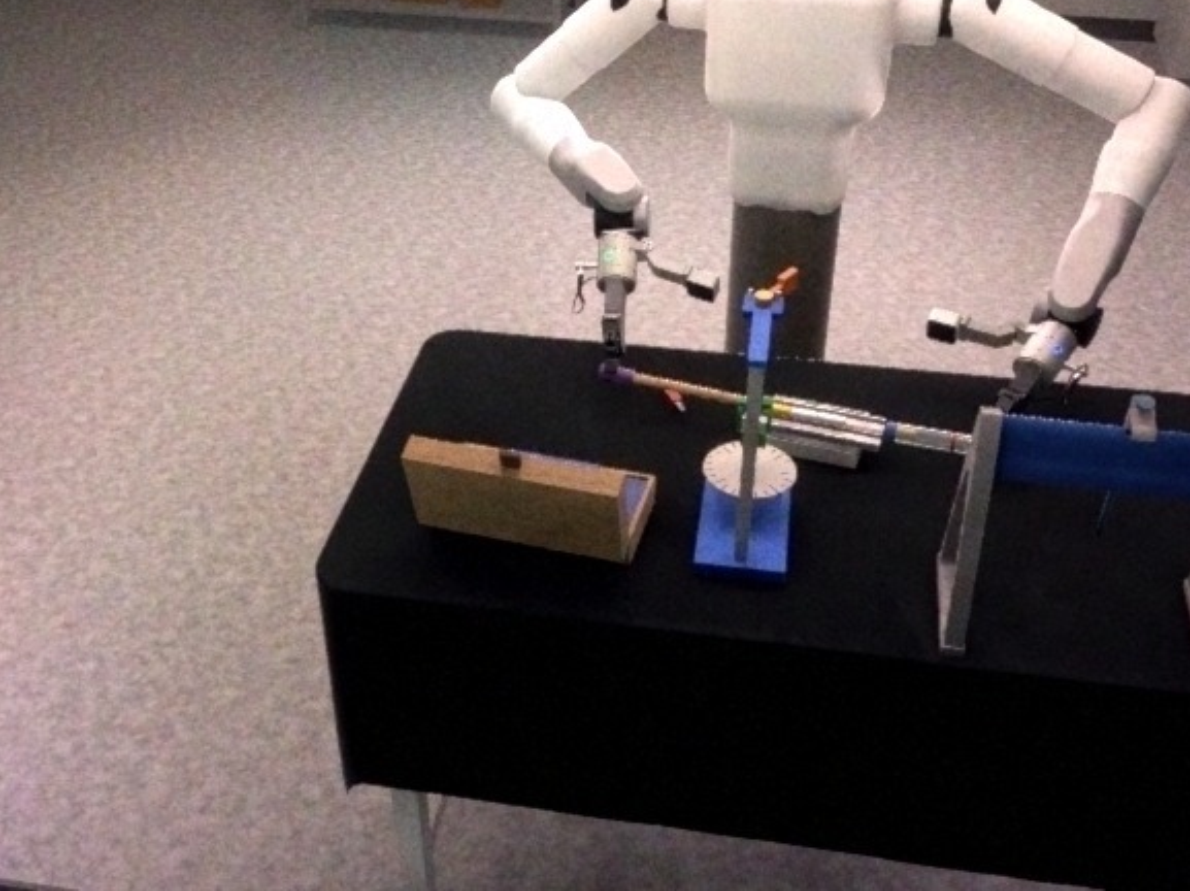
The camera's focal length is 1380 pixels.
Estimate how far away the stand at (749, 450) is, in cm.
163.5
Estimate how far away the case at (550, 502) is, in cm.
170.1
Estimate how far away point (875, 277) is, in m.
3.711
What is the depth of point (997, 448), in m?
1.440
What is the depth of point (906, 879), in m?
2.155
